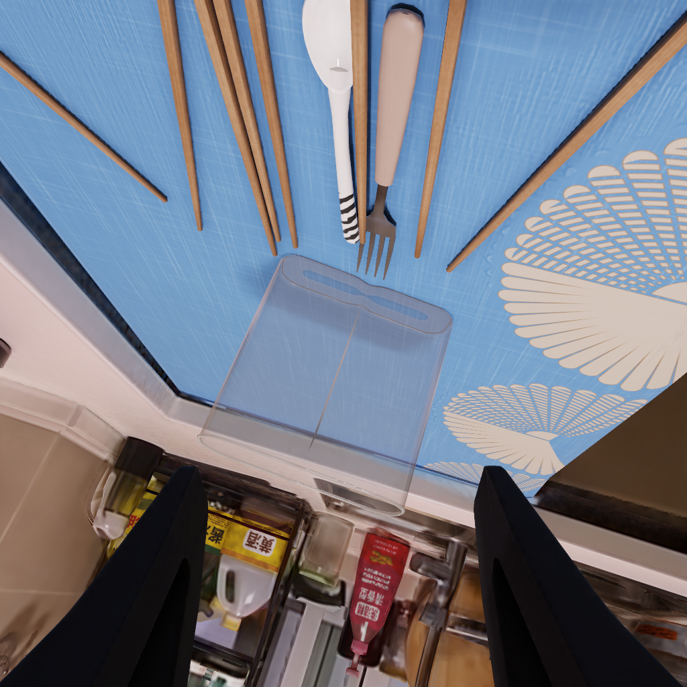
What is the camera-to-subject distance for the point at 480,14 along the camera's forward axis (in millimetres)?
221

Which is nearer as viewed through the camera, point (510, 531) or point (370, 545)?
point (510, 531)

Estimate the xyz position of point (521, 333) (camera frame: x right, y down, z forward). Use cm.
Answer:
(12.9, -0.8, 41.7)

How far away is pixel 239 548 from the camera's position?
1160 mm

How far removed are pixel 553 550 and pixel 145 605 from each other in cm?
5.7

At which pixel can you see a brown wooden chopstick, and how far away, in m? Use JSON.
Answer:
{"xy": [447, 52], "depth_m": 0.232}

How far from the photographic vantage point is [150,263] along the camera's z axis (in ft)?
1.696

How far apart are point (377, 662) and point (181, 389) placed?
786 millimetres

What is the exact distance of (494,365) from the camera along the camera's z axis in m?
0.476

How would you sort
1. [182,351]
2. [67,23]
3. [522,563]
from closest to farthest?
1. [522,563]
2. [67,23]
3. [182,351]

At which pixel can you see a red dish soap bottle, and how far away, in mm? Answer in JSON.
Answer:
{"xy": [376, 569], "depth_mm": 1204}

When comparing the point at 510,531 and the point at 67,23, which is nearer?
the point at 510,531

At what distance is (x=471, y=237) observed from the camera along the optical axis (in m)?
0.340

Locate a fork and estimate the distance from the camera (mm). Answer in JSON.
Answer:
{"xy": [394, 76], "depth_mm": 247}

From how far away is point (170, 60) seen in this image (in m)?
0.284

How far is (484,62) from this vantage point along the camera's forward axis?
0.238m

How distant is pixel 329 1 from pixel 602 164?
140 mm

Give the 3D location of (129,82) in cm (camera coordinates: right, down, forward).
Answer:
(-11.8, -14.4, 31.7)

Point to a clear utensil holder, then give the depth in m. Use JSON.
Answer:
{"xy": [355, 441], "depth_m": 0.371}

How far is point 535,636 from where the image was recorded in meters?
0.077

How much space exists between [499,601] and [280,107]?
0.267 m
